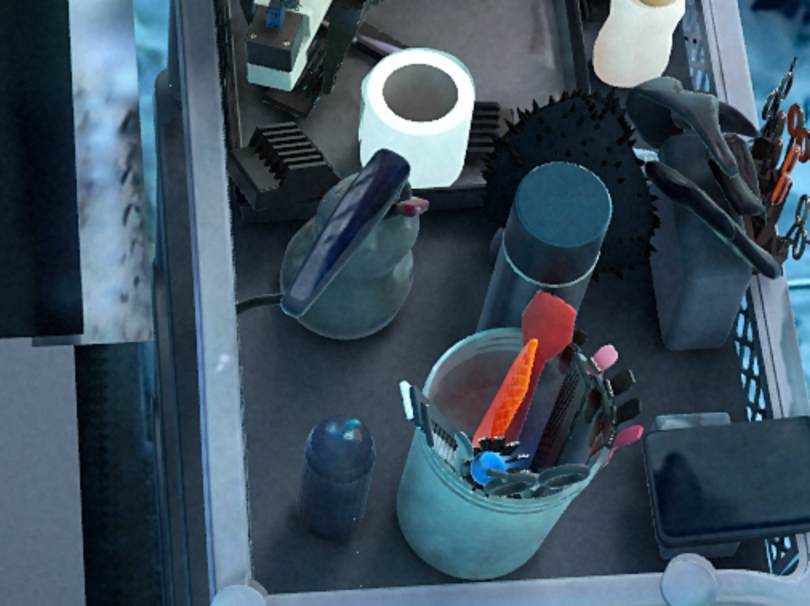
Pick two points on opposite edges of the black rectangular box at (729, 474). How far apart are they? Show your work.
Real size ≈ 7.5 cm
Edges: (724, 423), (736, 541)
Size in pixels = √((736 - 724)² + (541 - 423)²) = 119 px
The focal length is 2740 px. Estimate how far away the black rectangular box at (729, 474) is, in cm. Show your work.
Distance from the camera = focal length × real size / size in pixels = 2740 × 7.5 / 119 = 172.7 cm
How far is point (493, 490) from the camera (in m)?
1.514
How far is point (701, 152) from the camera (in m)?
1.706
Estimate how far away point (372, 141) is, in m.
1.758
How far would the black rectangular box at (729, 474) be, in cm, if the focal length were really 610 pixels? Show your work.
Distance from the camera = focal length × real size / size in pixels = 610 × 7.5 / 119 = 38.4 cm
